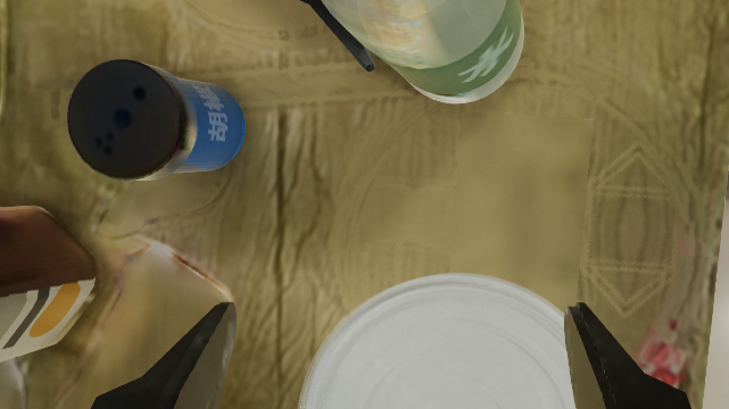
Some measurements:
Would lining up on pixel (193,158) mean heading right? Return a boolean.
false
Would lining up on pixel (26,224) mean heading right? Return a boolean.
false
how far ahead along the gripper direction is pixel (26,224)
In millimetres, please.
Along the tool axis, pixel (26,224) sits beyond the tool tip by 204 millimetres.
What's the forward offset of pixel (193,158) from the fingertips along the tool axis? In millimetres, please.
Depth-wise, along the approach, pixel (193,158) lies in front of the fingers by 191 millimetres.
